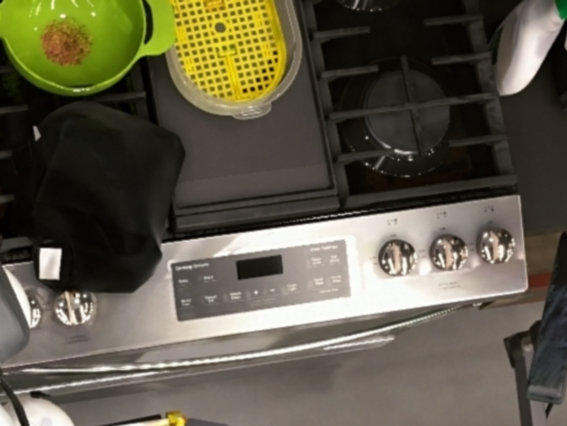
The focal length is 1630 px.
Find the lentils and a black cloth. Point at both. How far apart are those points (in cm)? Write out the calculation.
Lentils: pixel (72, 27), depth ~ 217.0 cm
Black cloth: pixel (123, 182), depth ~ 203.4 cm
Gap in the image plane ~ 22.8 cm
Depth gap = 217.0 - 203.4 = 13.6 cm
Distance = sqrt(gap in the image plane**2 + depth gap**2) = sqrt(22.8**2 + 13.6**2) = 26.5 cm
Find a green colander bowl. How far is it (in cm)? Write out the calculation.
Position in the image: (21, 36)
Edges: (4, 48), (167, 48)
Size in pixels = 167 - 4 = 163 px
Physical size ~ 21.2 cm
Depth = focal length * physical size / size in pixels = 1630 * 21.2 / 163 = 212.0 cm
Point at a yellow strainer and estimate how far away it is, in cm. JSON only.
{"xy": [235, 98], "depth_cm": 218.2}
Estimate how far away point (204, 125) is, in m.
2.19
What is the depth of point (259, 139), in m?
2.20
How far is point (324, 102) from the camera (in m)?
2.22
